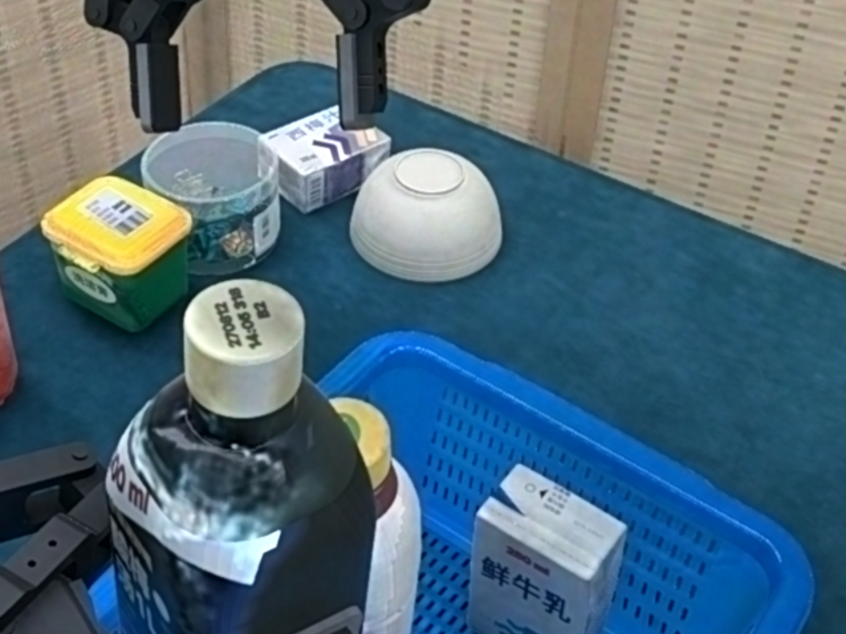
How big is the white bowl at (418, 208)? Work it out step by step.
Actual size ≈ 11.1 cm
Edge pixels: (352, 215), (499, 215)
Size in pixels = 499 − 352 = 147 px
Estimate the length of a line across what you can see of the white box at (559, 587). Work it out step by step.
Actual size ≈ 8.3 cm
Edge pixels: (473, 538), (607, 614)
Size in pixels = √((607 − 473)² + (614 − 538)²) = 154 px
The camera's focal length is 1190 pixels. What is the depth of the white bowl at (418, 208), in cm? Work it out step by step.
Distance = focal length × actual size / size in pixels = 1190 × 11.1 / 147 = 89.9 cm
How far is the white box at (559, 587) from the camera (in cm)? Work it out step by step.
Distance = focal length × actual size / size in pixels = 1190 × 8.3 / 154 = 64.1 cm
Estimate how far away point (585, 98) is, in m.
1.409
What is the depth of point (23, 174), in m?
1.500
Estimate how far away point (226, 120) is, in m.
1.043
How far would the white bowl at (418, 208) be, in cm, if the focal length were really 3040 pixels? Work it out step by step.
Distance = focal length × actual size / size in pixels = 3040 × 11.1 / 147 = 229.6 cm
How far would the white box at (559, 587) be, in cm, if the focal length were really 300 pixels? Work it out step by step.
Distance = focal length × actual size / size in pixels = 300 × 8.3 / 154 = 16.2 cm
